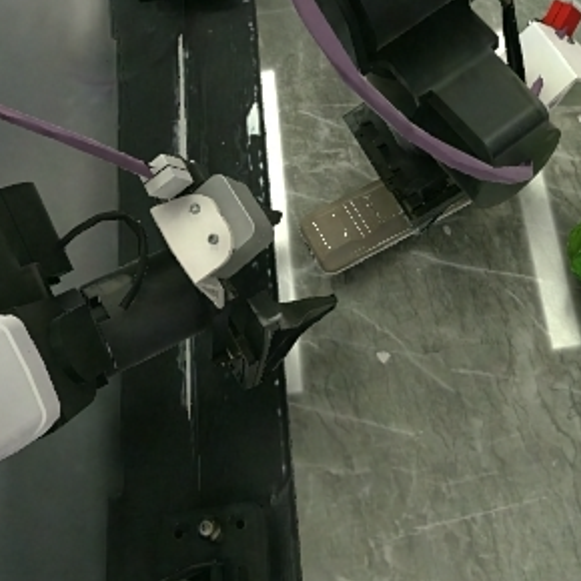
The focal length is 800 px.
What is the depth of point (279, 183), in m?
0.64
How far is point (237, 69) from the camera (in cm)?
67.7
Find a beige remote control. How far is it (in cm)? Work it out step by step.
Pixel: (355, 219)
Endpoints: (339, 198), (368, 257)
Apparent size = sqrt((368 - 339)^2 + (257 - 198)^2) = 66 px
Real size ≈ 5.2 cm
Distance from the camera = focal length * real size / apparent size = 800 * 5.2 / 66 = 63.0 cm
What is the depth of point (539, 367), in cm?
56.5
